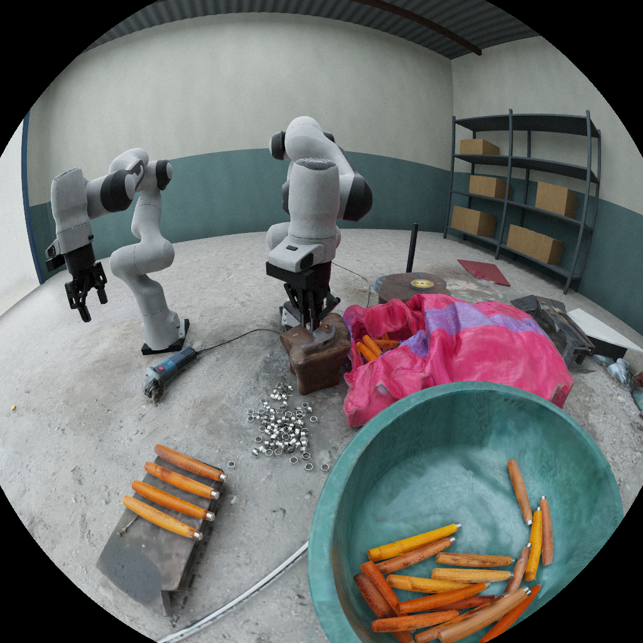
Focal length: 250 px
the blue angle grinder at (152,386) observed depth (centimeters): 59.8
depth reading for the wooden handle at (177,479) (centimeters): 34.3
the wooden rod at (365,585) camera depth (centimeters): 21.3
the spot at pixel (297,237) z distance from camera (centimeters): 39.8
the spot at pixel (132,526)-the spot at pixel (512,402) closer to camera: spot at pixel (132,526)
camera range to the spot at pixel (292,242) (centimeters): 40.9
